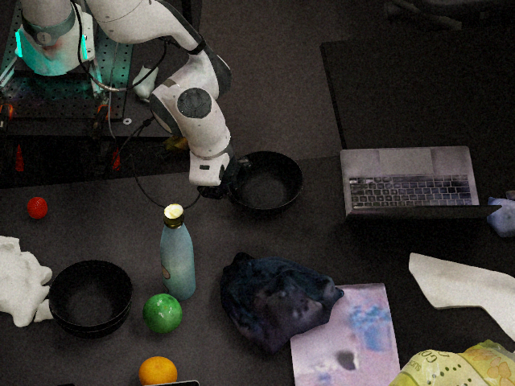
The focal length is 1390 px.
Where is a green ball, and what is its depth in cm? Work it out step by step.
Location: (160, 317)
Endpoints: (148, 299), (176, 327)
Apparent span = √((176 - 148)² + (327 - 299)²) = 40 px
Physical span ≈ 8.3 cm
Distance = focal length × physical span / apparent span = 1390 × 8.3 / 40 = 288.4 cm
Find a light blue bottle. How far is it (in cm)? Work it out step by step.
Location: (178, 281)
Endpoints: (161, 263), (193, 261)
Apparent span = √((193 - 161)² + (263 - 261)²) = 32 px
Physical span ≈ 6.7 cm
Distance = focal length × physical span / apparent span = 1390 × 6.7 / 32 = 291.0 cm
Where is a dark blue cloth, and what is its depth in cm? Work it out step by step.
Location: (283, 294)
Endpoints: (222, 272), (318, 326)
Apparent span = √((318 - 222)² + (326 - 272)²) = 110 px
Physical span ≈ 23.8 cm
Distance = focal length × physical span / apparent span = 1390 × 23.8 / 110 = 300.7 cm
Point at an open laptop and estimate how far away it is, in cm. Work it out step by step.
Location: (373, 185)
Endpoints: (342, 186), (475, 182)
Apparent span = √((475 - 342)² + (186 - 182)²) = 133 px
Physical span ≈ 29.9 cm
Distance = focal length × physical span / apparent span = 1390 × 29.9 / 133 = 312.5 cm
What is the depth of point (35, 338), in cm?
286.7
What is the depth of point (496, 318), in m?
2.88
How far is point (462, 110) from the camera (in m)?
3.29
